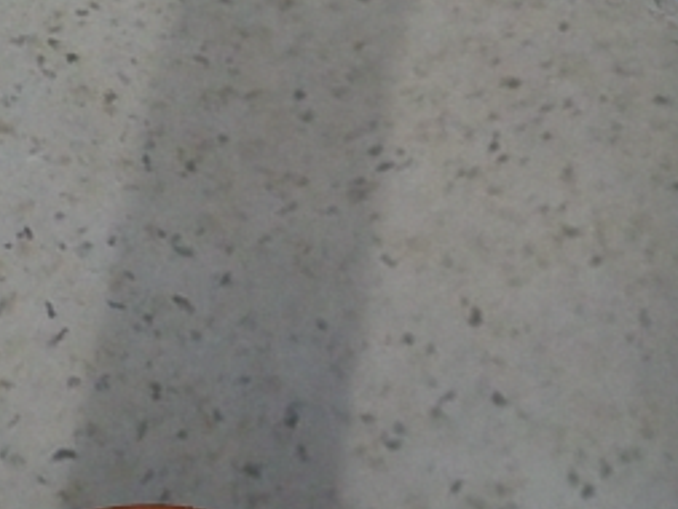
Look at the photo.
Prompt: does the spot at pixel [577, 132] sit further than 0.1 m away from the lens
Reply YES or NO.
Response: YES.

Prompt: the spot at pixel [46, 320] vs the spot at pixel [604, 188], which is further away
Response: spot at pixel [604, 188]

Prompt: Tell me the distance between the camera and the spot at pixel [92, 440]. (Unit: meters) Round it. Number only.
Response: 0.21

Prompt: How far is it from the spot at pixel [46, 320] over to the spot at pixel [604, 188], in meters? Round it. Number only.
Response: 0.13

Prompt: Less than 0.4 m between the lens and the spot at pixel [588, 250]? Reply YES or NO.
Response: YES.

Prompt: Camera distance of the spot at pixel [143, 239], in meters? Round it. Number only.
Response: 0.23

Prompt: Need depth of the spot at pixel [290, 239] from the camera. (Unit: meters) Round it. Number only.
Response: 0.24

